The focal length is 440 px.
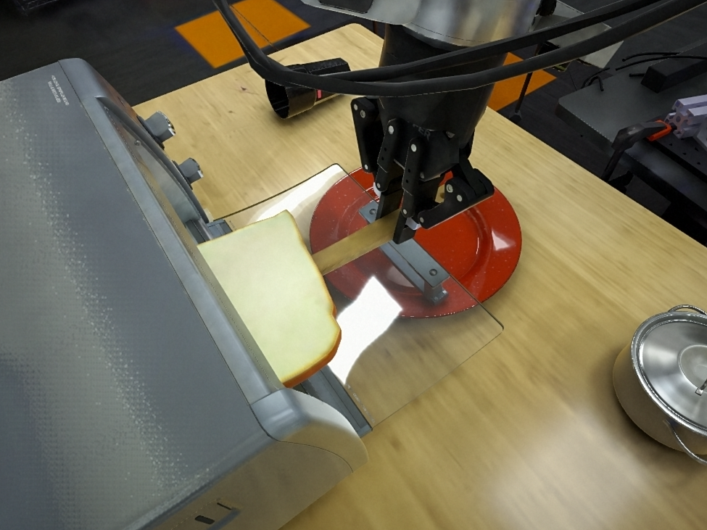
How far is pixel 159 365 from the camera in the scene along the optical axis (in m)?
0.210

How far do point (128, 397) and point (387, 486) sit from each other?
273mm

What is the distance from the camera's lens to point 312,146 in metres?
0.682

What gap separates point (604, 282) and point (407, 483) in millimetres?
320

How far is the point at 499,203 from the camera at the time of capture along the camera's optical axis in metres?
0.561

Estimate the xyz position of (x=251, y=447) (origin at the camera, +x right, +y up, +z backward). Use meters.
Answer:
(-0.043, -0.078, -0.189)

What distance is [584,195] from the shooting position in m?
0.592

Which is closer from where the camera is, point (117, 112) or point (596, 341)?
point (117, 112)

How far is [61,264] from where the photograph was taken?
0.248 m

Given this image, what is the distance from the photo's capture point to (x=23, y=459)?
188 millimetres

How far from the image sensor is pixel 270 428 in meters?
0.191

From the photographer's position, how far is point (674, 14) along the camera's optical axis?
14.7 centimetres

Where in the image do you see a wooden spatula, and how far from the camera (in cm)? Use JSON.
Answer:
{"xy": [378, 233], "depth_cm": 37.5}

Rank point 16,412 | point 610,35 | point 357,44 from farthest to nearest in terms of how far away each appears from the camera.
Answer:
point 357,44 → point 16,412 → point 610,35

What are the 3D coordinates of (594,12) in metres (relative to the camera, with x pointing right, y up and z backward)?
(0.090, 0.094, -0.164)

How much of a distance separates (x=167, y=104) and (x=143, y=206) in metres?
0.588

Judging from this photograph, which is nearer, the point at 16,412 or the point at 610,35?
the point at 610,35

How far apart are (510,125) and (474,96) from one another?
0.478 m
